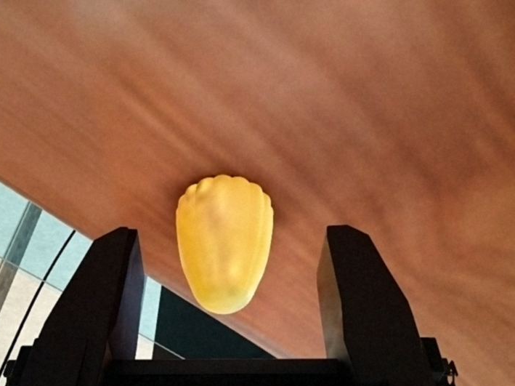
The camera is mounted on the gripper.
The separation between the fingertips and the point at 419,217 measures 6.6 cm.
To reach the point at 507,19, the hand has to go right.
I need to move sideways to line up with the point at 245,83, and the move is 0.4 cm to the right.
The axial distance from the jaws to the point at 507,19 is 2.3 cm.
